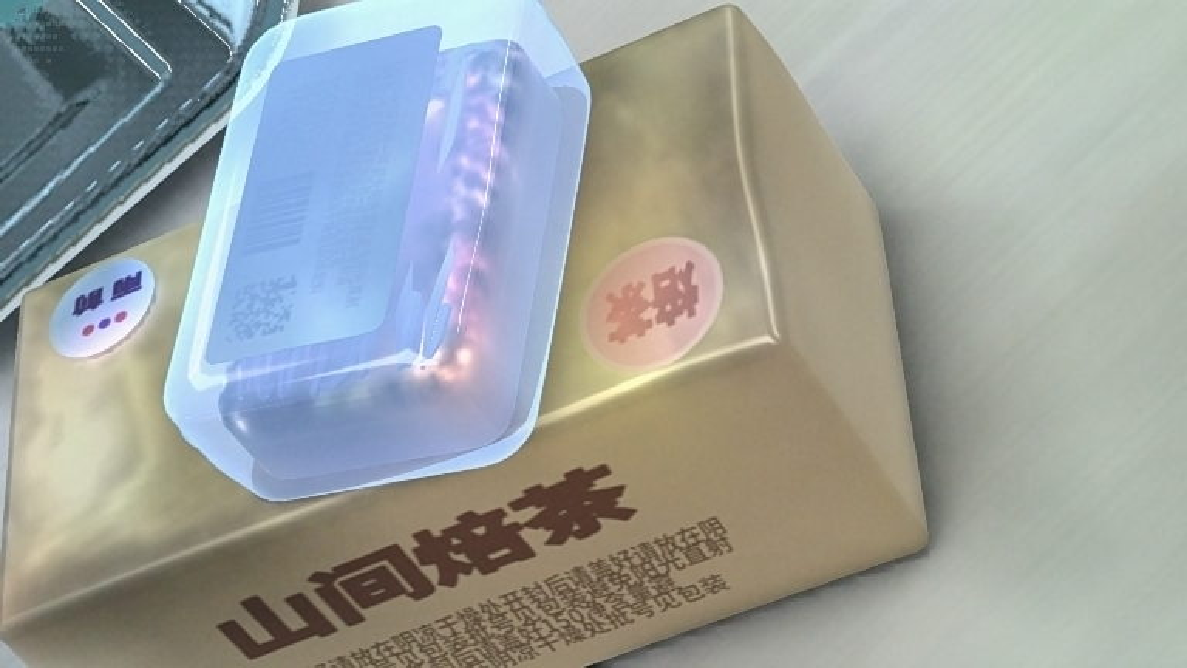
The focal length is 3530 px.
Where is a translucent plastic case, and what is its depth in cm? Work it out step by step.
Position in the image: (394, 119)
Edge pixels: (205, 214), (562, 279)
Span in the image = √((562 − 205)² + (279 − 214)²) = 363 px
Physical span ≈ 6.5 cm
Depth = focal length × physical span / span in the image = 3530 × 6.5 / 363 = 63.2 cm
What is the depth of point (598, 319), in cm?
61.0
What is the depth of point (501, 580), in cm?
63.0
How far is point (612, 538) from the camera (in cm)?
62.4
